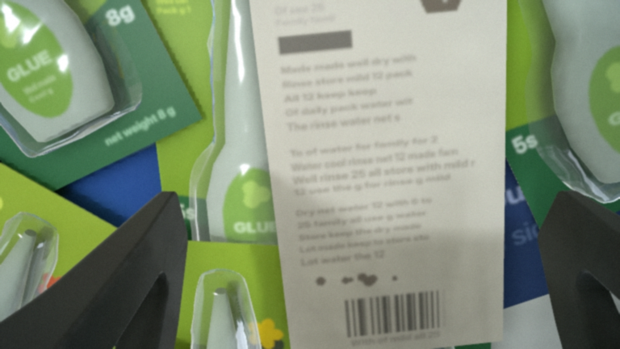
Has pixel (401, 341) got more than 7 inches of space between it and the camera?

no

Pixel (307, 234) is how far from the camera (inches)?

5.0 inches

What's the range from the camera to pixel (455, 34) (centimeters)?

11.4 centimeters

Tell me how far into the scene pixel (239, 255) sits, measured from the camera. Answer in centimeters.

13.1 centimeters

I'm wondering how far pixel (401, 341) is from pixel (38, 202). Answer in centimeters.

11.3 centimeters

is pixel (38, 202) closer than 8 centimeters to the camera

no

